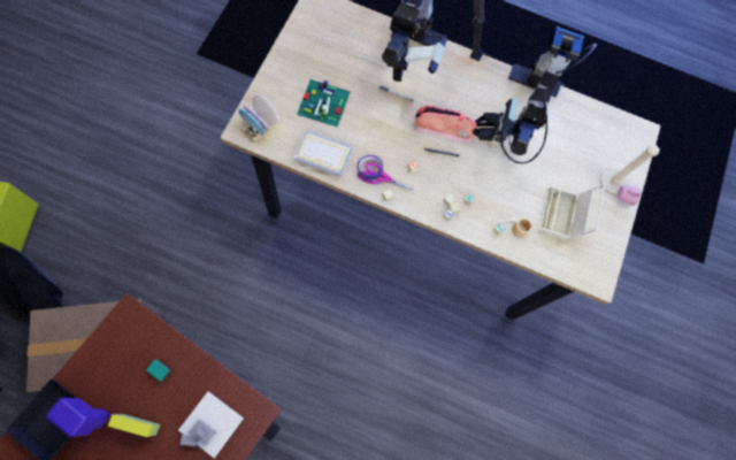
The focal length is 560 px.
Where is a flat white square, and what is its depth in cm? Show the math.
Location: (228, 416)
Opposite edges: (193, 410), (228, 438)
Size in the image = √((228 - 193)² + (438 - 410)²) = 45 px
Actual size ≈ 14.7 cm
Depth = focal length · actual size / size in the image = 560 · 14.7 / 45 = 182.9 cm
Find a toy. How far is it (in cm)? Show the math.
Location: (317, 97)
Opposite edges: (304, 95), (343, 109)
Size in the image = √((343 - 304)² + (109 - 95)²) = 41 px
Actual size ≈ 15.3 cm
Depth = focal length · actual size / size in the image = 560 · 15.3 / 41 = 209.0 cm
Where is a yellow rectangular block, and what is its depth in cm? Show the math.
Location: (148, 429)
Opposite edges: (110, 418), (157, 432)
Size in the image = √((157 - 110)² + (432 - 418)²) = 49 px
Actual size ≈ 15.0 cm
Depth = focal length · actual size / size in the image = 560 · 15.0 / 49 = 171.4 cm
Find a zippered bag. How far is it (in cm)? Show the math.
Location: (457, 128)
Opposite edges: (415, 115), (472, 129)
Size in the image = √((472 - 415)² + (129 - 115)²) = 59 px
Actual size ≈ 21.8 cm
Depth = focal length · actual size / size in the image = 560 · 21.8 / 59 = 206.9 cm
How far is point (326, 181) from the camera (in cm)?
200.4
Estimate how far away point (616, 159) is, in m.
2.12
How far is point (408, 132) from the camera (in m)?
2.09
